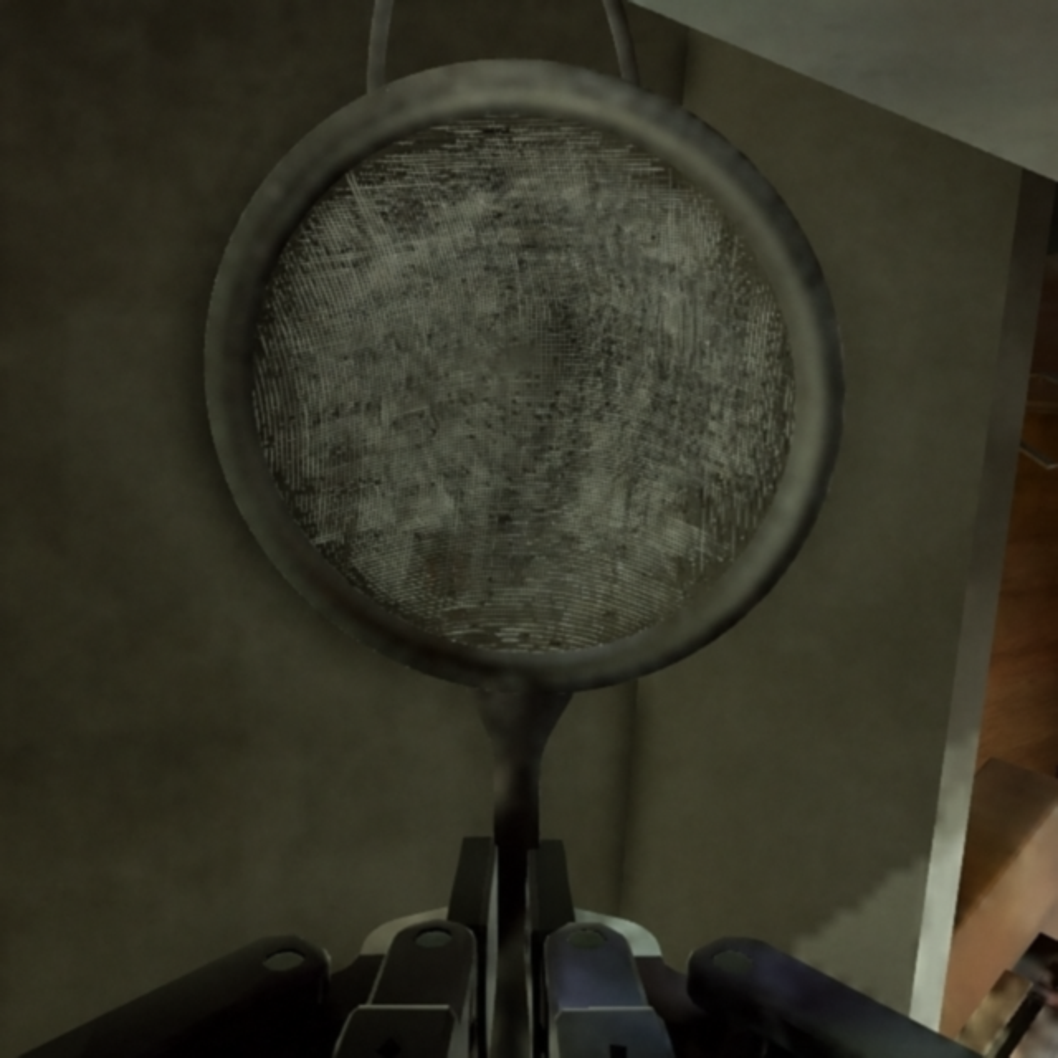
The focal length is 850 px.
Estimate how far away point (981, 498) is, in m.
0.15
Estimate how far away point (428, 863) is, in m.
0.19
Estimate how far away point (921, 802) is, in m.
0.16
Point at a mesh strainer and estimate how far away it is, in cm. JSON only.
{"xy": [638, 116], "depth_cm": 11.2}
